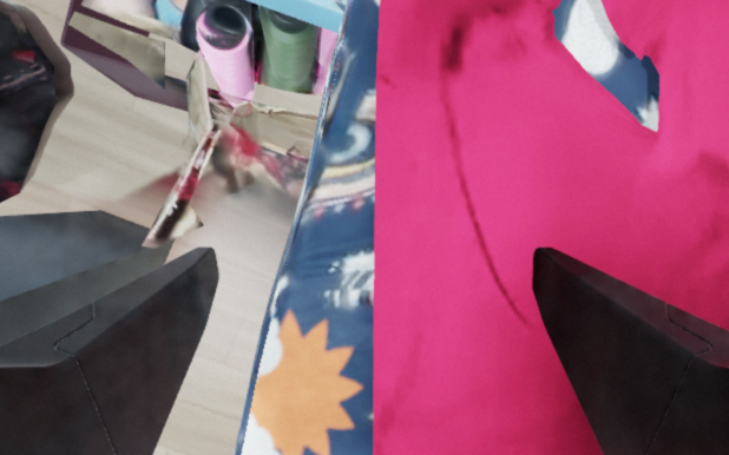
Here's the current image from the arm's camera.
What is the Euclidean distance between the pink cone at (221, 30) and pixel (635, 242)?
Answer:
523mm
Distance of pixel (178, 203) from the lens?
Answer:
546mm
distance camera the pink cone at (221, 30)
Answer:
516mm
